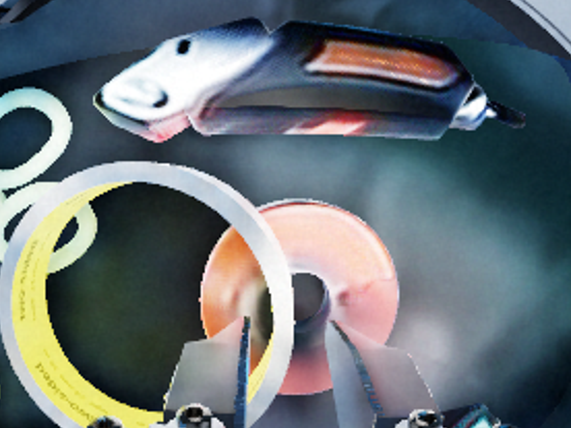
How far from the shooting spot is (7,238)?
158 millimetres

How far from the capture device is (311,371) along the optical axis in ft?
0.521

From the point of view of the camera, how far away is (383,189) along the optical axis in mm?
173

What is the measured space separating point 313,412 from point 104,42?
16.0 cm

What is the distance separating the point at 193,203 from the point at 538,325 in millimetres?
154

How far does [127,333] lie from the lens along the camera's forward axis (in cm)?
16.6

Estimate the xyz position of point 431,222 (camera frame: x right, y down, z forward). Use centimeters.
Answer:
(5.5, 0.2, 17.6)

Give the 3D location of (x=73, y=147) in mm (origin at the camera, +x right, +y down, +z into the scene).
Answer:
(-75, -26, 159)

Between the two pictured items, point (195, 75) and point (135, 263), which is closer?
point (195, 75)

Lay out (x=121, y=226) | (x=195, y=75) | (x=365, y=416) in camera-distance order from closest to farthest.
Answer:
1. (x=365, y=416)
2. (x=195, y=75)
3. (x=121, y=226)

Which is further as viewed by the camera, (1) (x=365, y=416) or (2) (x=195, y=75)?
(2) (x=195, y=75)

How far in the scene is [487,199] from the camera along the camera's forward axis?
0.178m

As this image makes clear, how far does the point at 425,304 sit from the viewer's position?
7.02 inches

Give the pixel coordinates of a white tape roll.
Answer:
(73, 410)

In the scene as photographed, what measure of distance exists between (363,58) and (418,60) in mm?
19

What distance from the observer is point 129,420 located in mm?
148

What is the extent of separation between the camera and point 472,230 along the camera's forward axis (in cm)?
17.8

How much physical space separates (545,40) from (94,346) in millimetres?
179
